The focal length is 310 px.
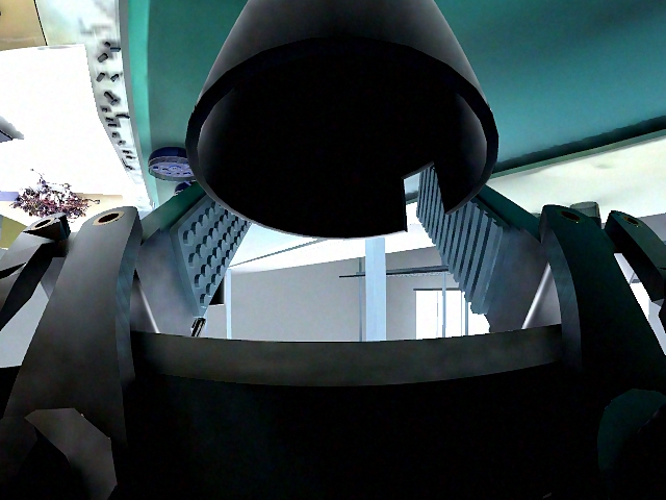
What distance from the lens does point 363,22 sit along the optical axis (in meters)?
0.03

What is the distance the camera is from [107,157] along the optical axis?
0.25 meters

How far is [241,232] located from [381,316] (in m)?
0.65

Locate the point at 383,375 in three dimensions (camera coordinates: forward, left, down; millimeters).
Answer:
(25, -4, 11)

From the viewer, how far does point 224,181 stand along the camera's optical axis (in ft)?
0.23

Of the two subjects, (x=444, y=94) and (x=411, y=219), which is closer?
(x=444, y=94)

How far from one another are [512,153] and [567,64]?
0.17 meters

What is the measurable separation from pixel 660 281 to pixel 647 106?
29.7 cm

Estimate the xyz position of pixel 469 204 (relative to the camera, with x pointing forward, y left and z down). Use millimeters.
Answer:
(67, -32, -10)

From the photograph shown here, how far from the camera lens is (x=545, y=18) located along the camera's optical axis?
0.11 metres

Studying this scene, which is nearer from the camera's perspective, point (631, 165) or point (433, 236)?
point (433, 236)

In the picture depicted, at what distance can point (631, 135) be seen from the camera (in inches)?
8.10

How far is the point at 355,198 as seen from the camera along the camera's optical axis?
0.299 feet

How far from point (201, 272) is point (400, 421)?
57 millimetres

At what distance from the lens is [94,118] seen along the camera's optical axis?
178 millimetres

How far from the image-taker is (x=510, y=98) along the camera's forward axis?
7.86 inches

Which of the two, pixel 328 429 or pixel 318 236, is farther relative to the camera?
pixel 318 236

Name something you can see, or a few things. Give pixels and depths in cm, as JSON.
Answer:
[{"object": "black cylinder", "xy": [283, 131], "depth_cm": 9.4}]
